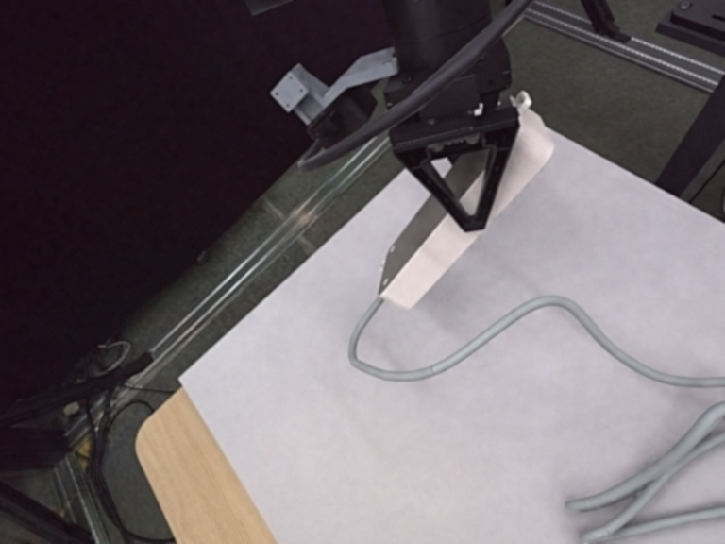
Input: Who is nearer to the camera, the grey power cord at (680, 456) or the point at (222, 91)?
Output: the grey power cord at (680, 456)
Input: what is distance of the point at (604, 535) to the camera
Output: around 11.4 inches
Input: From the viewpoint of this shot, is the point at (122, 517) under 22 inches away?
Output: no
